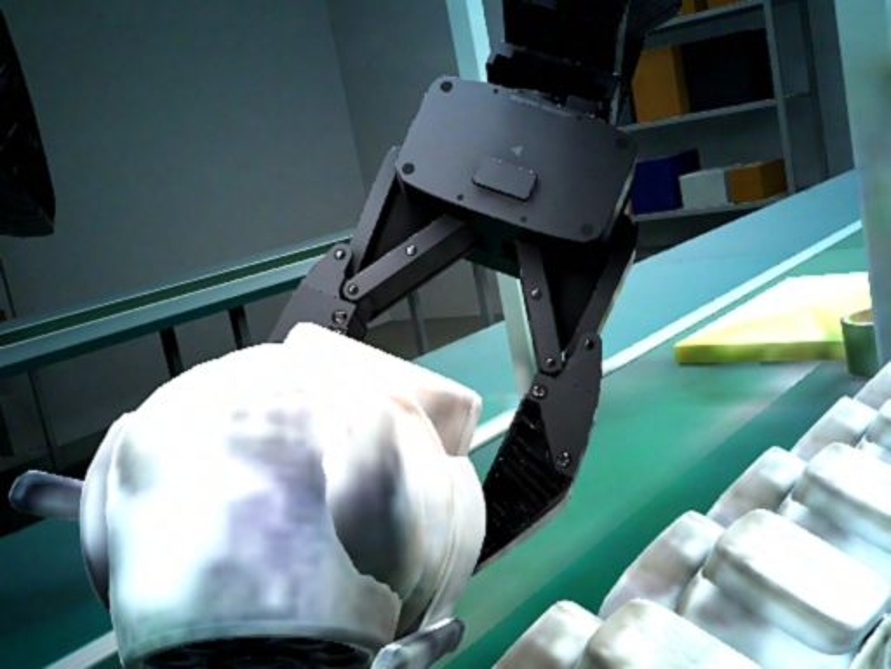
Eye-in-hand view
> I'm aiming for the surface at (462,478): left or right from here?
right
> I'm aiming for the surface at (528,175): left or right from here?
right
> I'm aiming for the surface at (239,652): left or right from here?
right
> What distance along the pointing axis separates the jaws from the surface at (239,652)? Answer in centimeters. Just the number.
3.3
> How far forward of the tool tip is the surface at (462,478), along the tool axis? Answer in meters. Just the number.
0.113
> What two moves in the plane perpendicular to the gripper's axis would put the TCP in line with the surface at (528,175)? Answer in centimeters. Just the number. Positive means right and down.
[8.1, -11.3]
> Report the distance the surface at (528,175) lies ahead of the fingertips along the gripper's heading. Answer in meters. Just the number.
0.168
